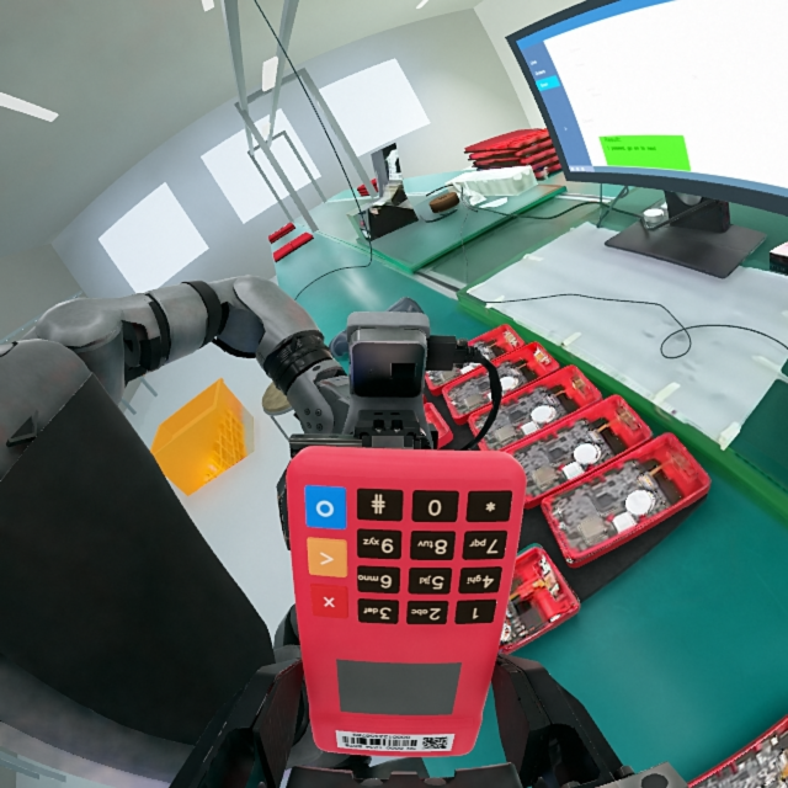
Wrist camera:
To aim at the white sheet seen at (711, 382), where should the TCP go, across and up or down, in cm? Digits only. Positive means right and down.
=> +27.7, -11.8
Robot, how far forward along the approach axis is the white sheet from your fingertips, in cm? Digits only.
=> 14.1
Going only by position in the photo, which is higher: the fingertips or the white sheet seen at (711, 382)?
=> the white sheet seen at (711, 382)
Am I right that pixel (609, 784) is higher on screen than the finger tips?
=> no
